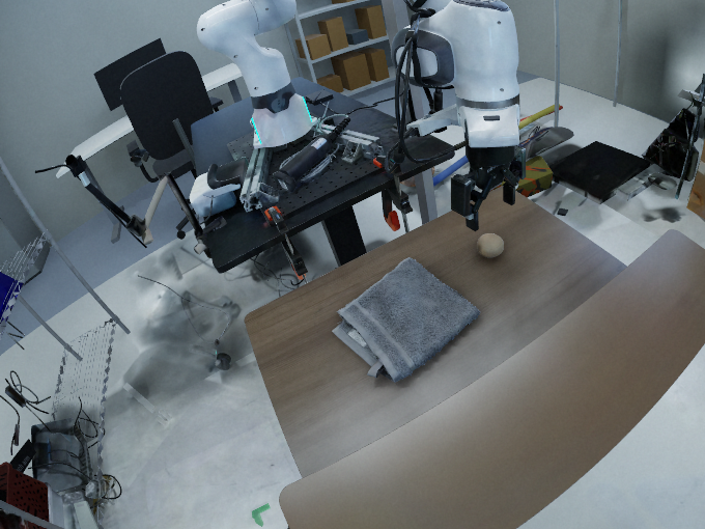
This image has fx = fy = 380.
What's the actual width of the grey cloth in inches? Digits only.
7.0
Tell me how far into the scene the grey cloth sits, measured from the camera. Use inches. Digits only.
23.4
